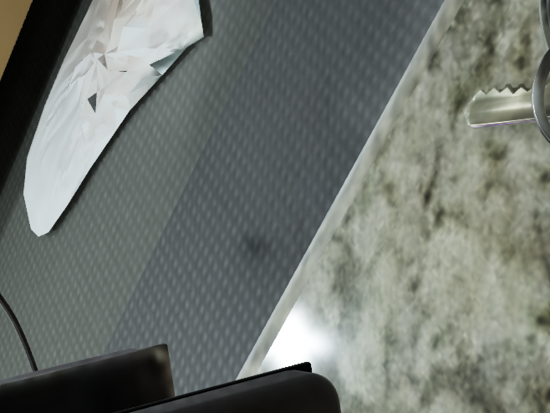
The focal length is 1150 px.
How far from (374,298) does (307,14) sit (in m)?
1.841

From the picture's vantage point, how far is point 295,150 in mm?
2022

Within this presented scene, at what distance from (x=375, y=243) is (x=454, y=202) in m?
0.026

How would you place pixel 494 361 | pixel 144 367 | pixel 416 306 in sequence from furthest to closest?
pixel 416 306
pixel 494 361
pixel 144 367

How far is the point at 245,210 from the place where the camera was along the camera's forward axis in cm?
211.7

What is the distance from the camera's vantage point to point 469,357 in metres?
0.240

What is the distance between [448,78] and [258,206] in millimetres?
1823

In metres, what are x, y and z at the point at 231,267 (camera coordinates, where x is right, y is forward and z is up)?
(-0.079, 2.118, -0.113)

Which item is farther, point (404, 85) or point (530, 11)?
point (404, 85)

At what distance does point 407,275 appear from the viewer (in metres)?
0.260

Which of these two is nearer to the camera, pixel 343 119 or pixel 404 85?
pixel 404 85

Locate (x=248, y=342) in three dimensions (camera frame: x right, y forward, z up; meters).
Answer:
(-0.046, 2.028, -0.240)

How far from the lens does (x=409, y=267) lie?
0.853 ft

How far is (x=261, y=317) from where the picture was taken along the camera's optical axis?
6.597 feet

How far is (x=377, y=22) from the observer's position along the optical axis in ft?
6.225

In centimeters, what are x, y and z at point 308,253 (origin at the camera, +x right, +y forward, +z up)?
(0.9, 29.5, -1.2)

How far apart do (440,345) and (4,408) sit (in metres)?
0.117

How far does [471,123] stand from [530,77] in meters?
0.016

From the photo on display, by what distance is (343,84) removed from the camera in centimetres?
194.3

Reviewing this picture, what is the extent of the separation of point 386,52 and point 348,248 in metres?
1.612

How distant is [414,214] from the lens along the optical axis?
0.262 m

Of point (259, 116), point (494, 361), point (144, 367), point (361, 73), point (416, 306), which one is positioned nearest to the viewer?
point (144, 367)
